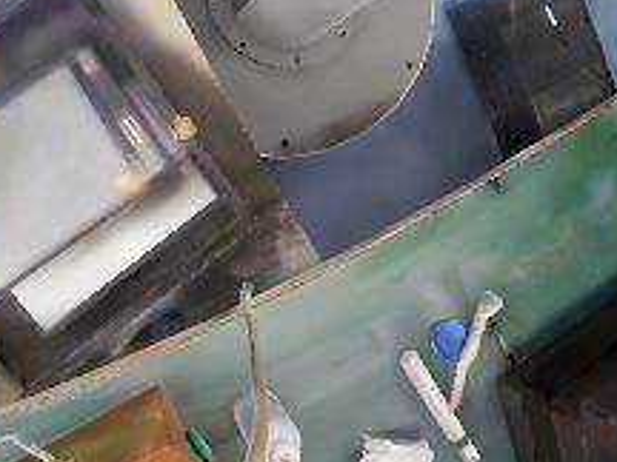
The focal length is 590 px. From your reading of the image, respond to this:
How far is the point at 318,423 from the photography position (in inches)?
19.31

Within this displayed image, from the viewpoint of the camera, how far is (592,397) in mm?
417

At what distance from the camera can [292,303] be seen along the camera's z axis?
0.469 metres

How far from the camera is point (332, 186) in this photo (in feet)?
4.142

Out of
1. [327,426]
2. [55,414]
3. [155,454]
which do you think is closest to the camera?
[155,454]

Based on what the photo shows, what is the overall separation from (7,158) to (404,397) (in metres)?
0.432

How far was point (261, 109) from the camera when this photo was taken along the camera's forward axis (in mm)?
854

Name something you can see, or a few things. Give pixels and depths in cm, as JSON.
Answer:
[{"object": "flat panel", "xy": [67, 269], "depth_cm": 55.2}]

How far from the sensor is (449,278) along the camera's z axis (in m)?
0.510

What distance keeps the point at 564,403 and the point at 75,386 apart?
1.285ft

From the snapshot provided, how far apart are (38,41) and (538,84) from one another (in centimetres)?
105.6

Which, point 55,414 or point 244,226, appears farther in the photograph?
point 244,226

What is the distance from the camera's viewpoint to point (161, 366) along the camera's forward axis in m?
0.443

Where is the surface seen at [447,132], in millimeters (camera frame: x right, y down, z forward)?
(325, -226, 1332)

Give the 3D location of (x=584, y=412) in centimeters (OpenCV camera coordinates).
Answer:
(21.3, 15.3, 41.8)

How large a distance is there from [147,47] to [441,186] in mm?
907

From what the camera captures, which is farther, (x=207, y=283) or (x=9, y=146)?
(x=207, y=283)

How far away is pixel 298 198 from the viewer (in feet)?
4.077
